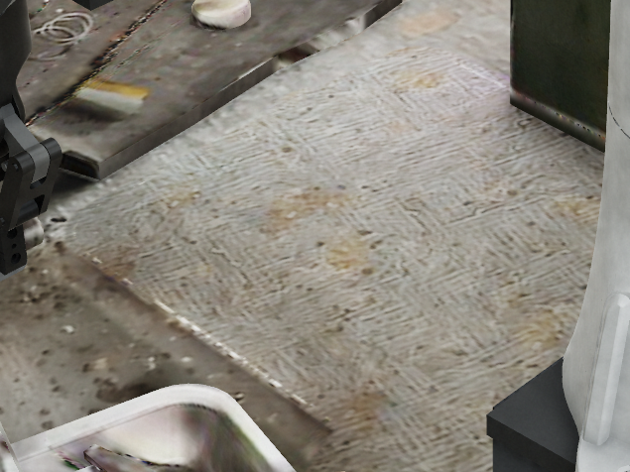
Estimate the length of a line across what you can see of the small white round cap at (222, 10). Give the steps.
True size: about 4.1 cm
Endpoints: (191, 10), (250, 10)
Size in pixels = 250 - 191 = 59 px
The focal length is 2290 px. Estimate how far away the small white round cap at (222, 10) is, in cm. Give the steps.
Distance = focal length * true size / size in pixels = 2290 * 4.1 / 59 = 159.1 cm
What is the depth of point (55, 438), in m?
1.192
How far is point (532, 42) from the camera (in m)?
1.451
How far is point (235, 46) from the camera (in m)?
1.554
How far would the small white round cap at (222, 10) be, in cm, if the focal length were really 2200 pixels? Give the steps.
Distance = focal length * true size / size in pixels = 2200 * 4.1 / 59 = 152.9 cm
